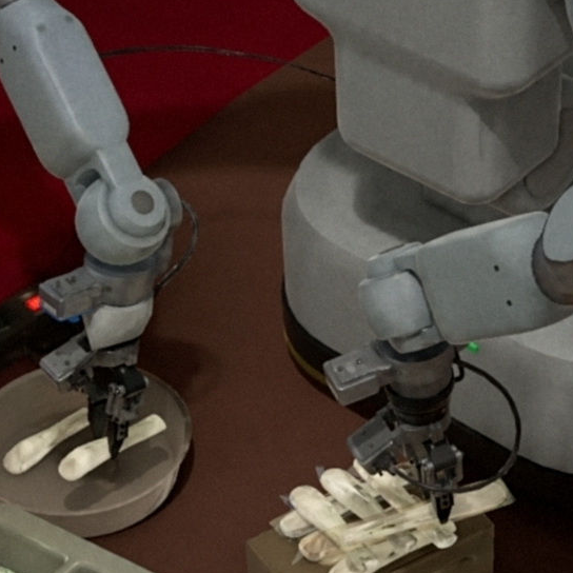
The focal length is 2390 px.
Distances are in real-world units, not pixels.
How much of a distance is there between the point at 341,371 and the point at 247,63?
116.4 centimetres

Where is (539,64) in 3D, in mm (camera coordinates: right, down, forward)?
(240, -210, 2258)

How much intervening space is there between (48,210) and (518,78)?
1.02 m

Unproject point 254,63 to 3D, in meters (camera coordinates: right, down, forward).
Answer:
(-0.045, -0.313, 3.363)

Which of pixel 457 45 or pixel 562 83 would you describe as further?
pixel 562 83

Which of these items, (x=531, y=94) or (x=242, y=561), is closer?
(x=531, y=94)

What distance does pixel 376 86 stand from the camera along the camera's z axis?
2.39 meters

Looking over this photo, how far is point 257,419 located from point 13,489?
0.976 feet

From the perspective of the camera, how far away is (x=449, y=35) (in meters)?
2.25

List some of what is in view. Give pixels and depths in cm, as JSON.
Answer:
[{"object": "wrapped cutlery pack", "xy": [416, 516], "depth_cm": 243.5}]

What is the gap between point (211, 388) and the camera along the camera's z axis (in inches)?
112.13

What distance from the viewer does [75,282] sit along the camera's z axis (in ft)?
8.15

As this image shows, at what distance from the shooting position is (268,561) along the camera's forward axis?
99.01 inches

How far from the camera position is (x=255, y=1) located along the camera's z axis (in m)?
3.49

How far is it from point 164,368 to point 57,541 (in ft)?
1.32

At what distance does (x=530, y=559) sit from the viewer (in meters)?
2.61

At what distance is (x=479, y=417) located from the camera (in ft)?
8.55
